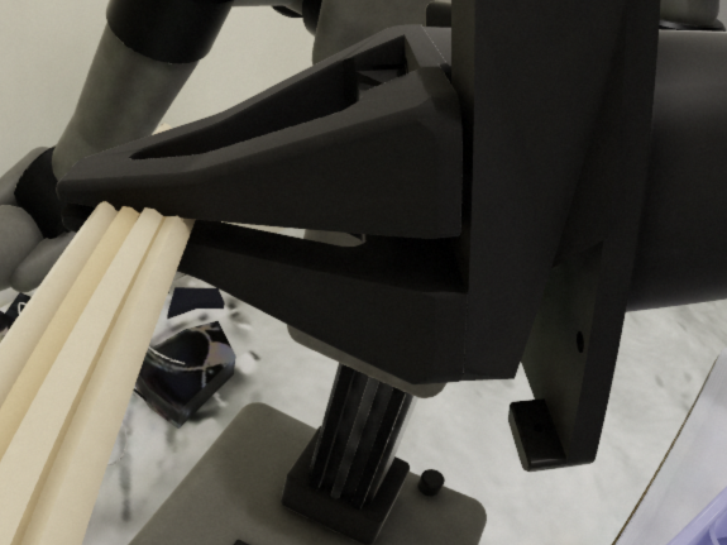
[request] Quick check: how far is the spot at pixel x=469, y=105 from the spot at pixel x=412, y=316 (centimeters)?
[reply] Around 3.4 cm.
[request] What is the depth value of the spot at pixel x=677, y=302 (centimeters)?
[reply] Maybe 12.4 cm.
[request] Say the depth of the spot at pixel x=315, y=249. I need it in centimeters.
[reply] About 11.7 cm.
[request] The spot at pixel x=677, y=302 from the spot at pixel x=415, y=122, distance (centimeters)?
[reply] 6.7 cm
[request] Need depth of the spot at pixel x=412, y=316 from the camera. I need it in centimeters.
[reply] I'd say 10.9 cm.
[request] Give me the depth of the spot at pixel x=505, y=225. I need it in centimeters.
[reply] 10.2 cm or so.
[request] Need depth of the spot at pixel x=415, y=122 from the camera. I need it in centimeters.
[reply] Looks like 9.3 cm.
